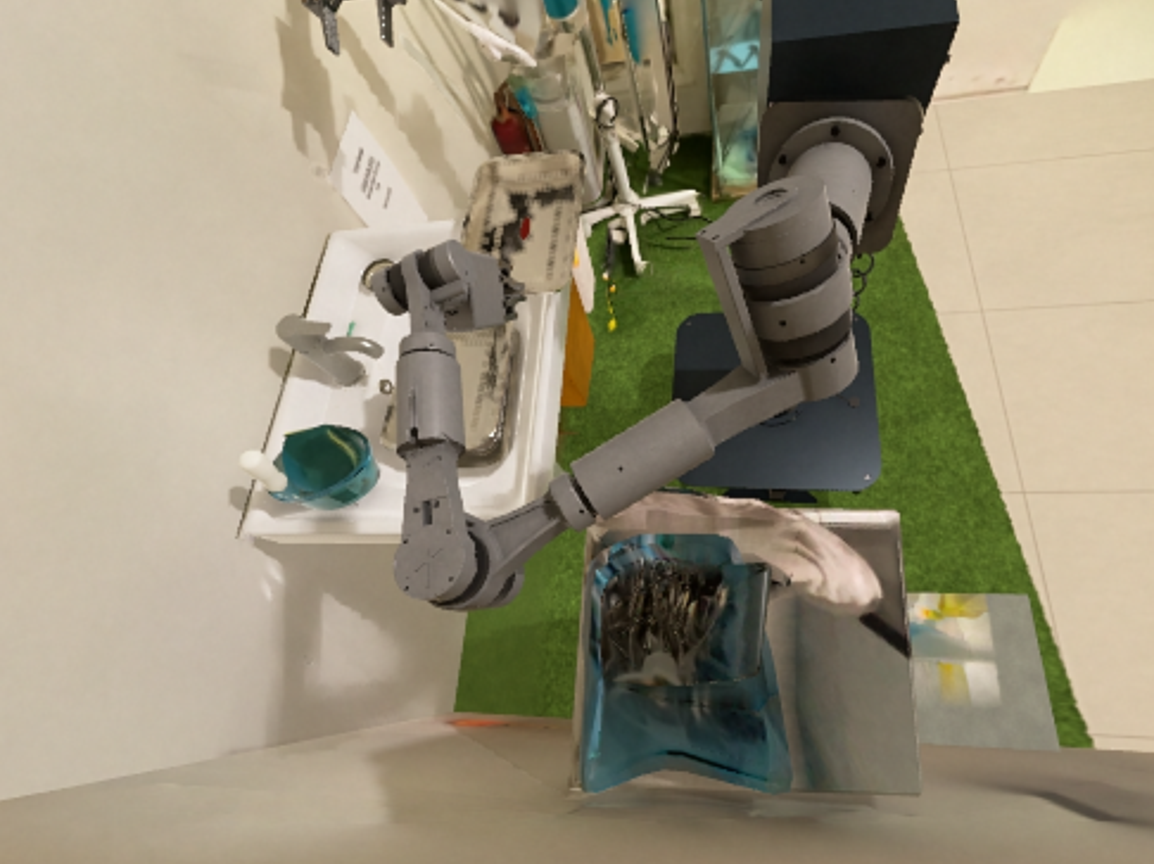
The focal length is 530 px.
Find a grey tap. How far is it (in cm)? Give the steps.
Location: (324, 352)
Endpoints: (292, 313), (365, 368)
Size in pixels = √((365 − 292)² + (368 − 313)²) = 91 px
True size ≈ 15.6 cm
Distance from the camera = focal length × true size ÷ size in pixels = 530 × 15.6 ÷ 91 = 90.9 cm
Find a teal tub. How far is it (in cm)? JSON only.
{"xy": [364, 473], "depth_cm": 83.5}
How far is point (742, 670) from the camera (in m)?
0.637
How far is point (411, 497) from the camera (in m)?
0.436
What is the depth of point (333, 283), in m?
1.010
